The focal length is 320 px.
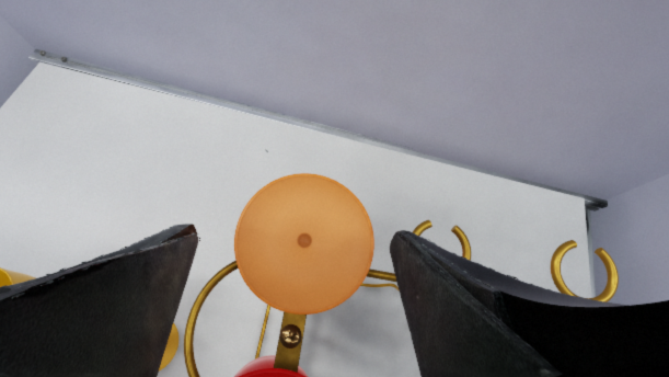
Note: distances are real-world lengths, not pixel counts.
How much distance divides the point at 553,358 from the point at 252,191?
51.4 cm

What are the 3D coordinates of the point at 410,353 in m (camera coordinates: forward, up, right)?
(0.466, -0.236, 0.107)

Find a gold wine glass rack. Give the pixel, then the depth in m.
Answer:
[189, 339], 0.154 m

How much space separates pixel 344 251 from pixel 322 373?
35.4cm

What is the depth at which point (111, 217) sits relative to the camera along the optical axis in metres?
0.50

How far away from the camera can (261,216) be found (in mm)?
173

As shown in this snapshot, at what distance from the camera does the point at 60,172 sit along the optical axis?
0.53m

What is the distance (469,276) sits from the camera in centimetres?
9.3

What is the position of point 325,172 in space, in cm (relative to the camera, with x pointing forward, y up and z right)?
(57.1, 2.9, -1.7)

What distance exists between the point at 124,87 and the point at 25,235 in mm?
318

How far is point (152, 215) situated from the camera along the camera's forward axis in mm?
512

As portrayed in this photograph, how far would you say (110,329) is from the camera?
0.08 metres

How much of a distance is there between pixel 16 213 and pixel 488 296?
27.57 inches

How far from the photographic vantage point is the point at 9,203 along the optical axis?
0.50m

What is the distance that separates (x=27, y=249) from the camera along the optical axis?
0.47 meters

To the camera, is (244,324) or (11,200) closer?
(244,324)

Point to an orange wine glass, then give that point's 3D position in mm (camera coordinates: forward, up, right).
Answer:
(303,235), at (177, -26, -18)

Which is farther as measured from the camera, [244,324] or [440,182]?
[440,182]

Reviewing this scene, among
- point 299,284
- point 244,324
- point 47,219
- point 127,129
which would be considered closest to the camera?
point 299,284
